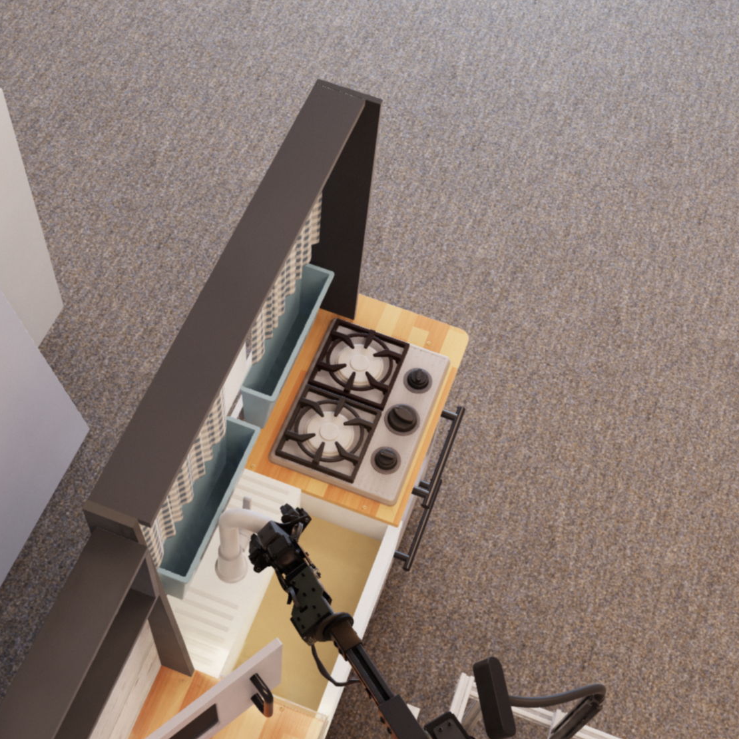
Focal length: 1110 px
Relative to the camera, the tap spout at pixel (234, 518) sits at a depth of 1.48 metres.
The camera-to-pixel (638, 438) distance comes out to 2.46 metres.
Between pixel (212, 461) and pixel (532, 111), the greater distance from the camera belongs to pixel (532, 111).
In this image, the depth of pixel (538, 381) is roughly 2.51 metres.
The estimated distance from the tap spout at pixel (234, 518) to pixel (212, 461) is 0.15 metres.
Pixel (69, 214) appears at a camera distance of 2.64 metres.
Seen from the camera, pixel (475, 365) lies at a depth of 2.52 metres.
